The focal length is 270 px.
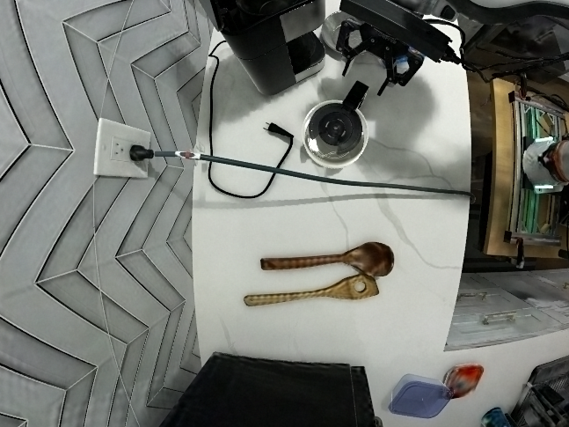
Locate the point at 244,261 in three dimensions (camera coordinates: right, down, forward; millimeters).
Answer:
(-89, 105, 581)

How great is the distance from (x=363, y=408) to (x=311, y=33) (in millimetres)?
756

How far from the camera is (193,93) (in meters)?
0.53

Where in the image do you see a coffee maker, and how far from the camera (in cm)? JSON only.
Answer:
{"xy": [295, 49], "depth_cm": 48.2}

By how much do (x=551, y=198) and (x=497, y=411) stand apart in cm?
75.2

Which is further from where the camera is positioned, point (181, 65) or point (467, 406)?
point (467, 406)

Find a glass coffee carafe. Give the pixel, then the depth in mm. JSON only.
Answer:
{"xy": [335, 123], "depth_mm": 433}

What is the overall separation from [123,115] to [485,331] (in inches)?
40.93

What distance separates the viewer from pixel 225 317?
600 mm

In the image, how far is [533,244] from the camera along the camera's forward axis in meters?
0.59

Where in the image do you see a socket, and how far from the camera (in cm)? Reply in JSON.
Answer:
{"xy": [117, 134], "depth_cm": 32.3}

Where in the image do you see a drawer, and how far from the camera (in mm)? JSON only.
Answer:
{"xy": [474, 301], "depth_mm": 843}

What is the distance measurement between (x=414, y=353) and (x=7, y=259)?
30.16 inches

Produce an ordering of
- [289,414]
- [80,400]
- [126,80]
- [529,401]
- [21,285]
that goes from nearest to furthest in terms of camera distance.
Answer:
[21,285], [80,400], [126,80], [289,414], [529,401]

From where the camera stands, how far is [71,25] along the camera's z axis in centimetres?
19.0

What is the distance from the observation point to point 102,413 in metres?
0.26

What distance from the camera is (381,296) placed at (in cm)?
53.9

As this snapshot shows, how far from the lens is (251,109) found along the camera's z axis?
0.56 meters

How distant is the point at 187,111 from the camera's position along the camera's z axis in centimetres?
52.5

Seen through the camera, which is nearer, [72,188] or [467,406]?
[72,188]

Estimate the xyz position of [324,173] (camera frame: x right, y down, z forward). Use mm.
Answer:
(81, -84, 540)
